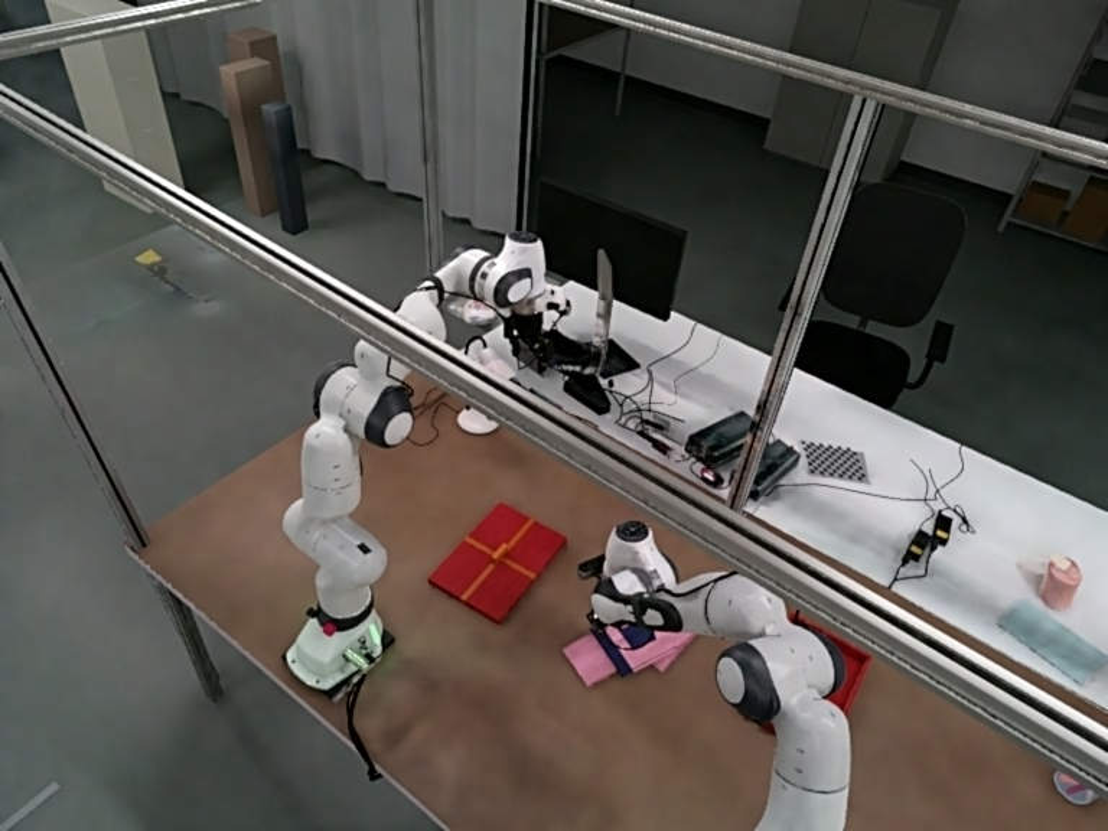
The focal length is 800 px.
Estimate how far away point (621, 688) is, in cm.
185.8
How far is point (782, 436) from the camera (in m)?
2.568
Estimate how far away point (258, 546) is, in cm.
208.6
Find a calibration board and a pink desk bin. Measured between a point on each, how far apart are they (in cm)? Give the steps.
Calibration board: pixel (850, 465), depth ≈ 248.5 cm
Pink desk bin: pixel (1065, 569), depth ≈ 208.9 cm
Gap across the image ≈ 48.5 cm
Depth gap = 248.5 - 208.9 = 39.6 cm
Distance = sqrt(gap across the image^2 + depth gap^2) = sqrt(48.5^2 + 39.6^2) = 62.6 cm
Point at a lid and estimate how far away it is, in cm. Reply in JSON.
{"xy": [521, 548], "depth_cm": 211.8}
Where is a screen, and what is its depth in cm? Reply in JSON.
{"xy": [628, 241], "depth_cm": 241.3}
